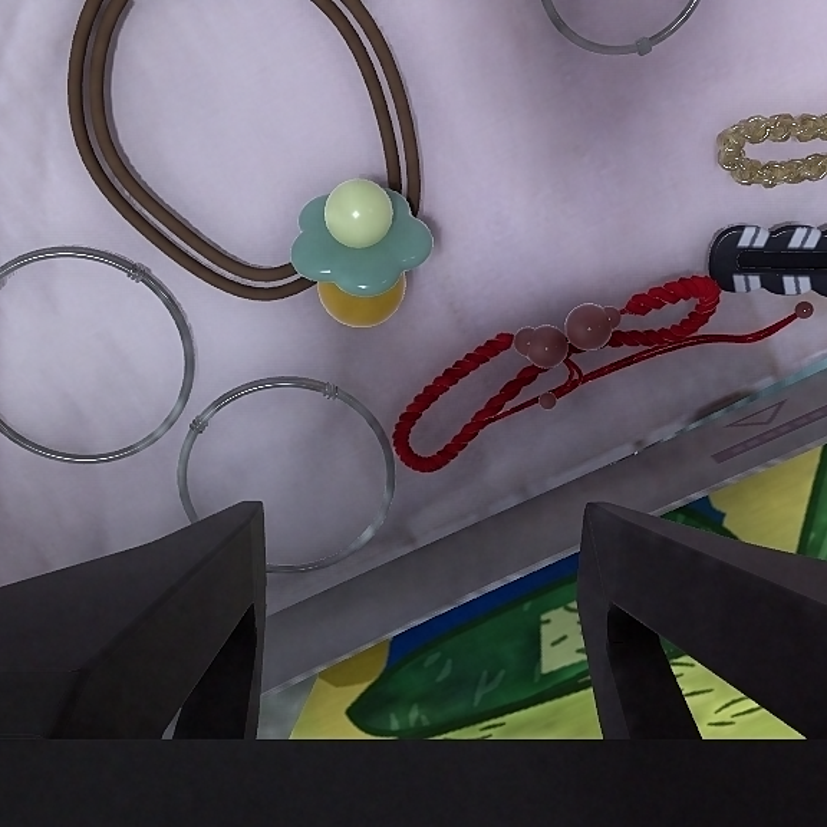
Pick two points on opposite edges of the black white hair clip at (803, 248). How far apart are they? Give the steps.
Physical size ≈ 1.4 cm
Edges: (803, 223), (803, 294)
Apparent size = 294 − 223 = 71 px
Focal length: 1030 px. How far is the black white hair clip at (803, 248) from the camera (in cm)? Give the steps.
Depth = focal length × physical size ÷ apparent size = 1030 × 1.4 ÷ 71 = 20.3 cm
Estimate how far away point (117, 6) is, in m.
0.176
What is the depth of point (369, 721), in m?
0.230
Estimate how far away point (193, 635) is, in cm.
8.0
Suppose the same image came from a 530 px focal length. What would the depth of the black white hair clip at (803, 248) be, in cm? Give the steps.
Depth = focal length × physical size ÷ apparent size = 530 × 1.4 ÷ 71 = 10.5 cm
